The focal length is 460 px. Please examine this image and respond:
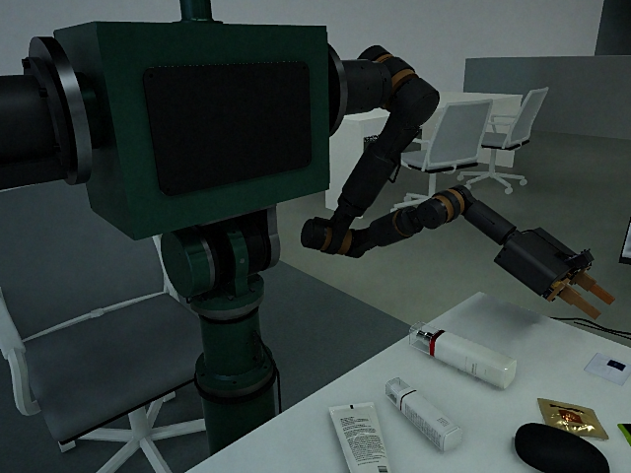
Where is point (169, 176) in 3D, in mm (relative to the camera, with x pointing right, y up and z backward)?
(-176, 72, -558)

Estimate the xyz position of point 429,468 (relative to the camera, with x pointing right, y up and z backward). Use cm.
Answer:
(13.4, -27.3, -54.5)

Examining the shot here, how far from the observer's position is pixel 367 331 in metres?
2.142

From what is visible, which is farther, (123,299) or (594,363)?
(123,299)

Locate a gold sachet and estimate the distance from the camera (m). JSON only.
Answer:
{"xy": [568, 418], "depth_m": 0.603}

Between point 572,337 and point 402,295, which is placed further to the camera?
point 402,295

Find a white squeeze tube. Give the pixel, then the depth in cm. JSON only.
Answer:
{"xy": [367, 439], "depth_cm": 55.5}

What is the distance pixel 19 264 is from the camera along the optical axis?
1325mm

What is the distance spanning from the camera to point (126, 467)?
1468 millimetres

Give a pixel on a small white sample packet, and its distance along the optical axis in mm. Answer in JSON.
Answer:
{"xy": [599, 361], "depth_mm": 716}

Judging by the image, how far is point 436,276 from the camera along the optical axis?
2.656 meters

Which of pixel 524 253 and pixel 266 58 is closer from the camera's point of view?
pixel 266 58

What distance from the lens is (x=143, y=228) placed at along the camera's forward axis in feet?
1.832

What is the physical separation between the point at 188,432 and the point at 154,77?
1280mm

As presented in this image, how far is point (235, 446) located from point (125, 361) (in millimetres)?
772

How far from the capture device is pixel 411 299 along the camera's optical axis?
242.2 cm

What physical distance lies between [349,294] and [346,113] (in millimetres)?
1767

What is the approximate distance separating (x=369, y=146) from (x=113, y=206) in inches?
20.09

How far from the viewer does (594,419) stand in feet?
1.989

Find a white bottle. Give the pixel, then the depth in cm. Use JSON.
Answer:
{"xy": [446, 437], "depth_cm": 55.4}

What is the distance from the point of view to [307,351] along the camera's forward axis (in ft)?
6.607
